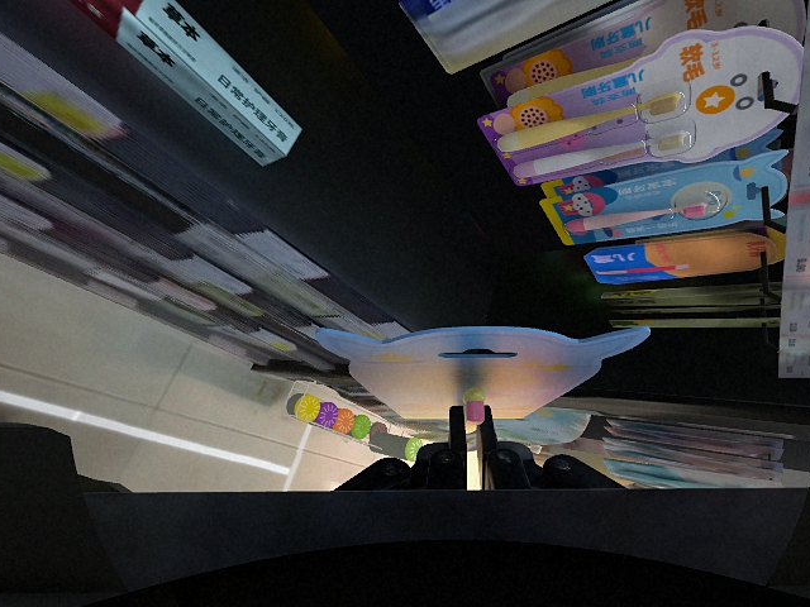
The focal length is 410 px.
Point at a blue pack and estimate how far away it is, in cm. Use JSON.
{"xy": [542, 355], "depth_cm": 12.0}
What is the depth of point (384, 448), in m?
1.267
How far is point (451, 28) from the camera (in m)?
0.298
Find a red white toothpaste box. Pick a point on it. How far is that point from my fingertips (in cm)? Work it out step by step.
Where the fingertips would meet: pixel (469, 424), depth ≈ 18.7 cm
Red white toothpaste box: pixel (142, 23), depth ≈ 32.2 cm
Forward = object depth - fingertip depth = 32.2 - 18.7 = 13.5 cm
Right of the fingertips ≈ -25.3 cm
Down from the fingertips ≈ -27.7 cm
Total distance = sqrt(forward^2 + right^2 + down^2) = sqrt(13.5^2 + (-25.3)^2 + (-27.7)^2) = 39.9 cm
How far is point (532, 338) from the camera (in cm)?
10.2
